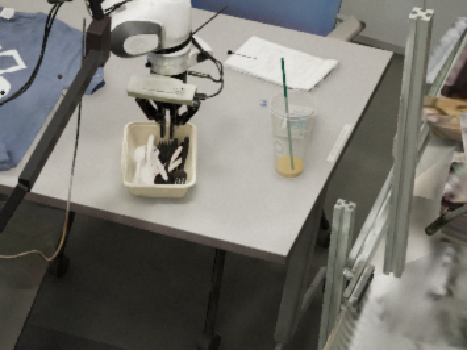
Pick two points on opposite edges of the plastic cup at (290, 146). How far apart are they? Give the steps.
Actual span: about 6.9 cm
Edge pixels: (273, 145), (307, 147)
Span in the image = sqrt((307 - 273)^2 + (147 - 145)^2) = 34 px
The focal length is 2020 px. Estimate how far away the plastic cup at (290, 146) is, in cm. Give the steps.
Distance = focal length * actual span / span in the image = 2020 * 6.9 / 34 = 409.9 cm
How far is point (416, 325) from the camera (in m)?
3.835
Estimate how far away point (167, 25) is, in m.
3.904
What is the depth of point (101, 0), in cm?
393.4
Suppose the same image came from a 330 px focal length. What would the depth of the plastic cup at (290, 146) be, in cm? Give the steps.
Distance = focal length * actual span / span in the image = 330 * 6.9 / 34 = 67.0 cm
